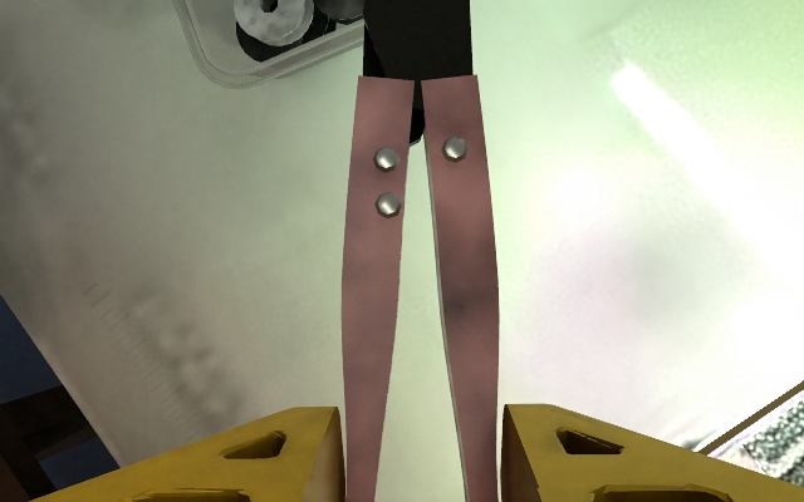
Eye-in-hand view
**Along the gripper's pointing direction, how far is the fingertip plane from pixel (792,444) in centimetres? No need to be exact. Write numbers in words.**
eleven centimetres

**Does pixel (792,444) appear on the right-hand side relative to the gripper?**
yes

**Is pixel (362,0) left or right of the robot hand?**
left

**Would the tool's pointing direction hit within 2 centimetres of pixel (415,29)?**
no

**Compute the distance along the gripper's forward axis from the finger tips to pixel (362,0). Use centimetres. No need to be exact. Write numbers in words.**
eighteen centimetres

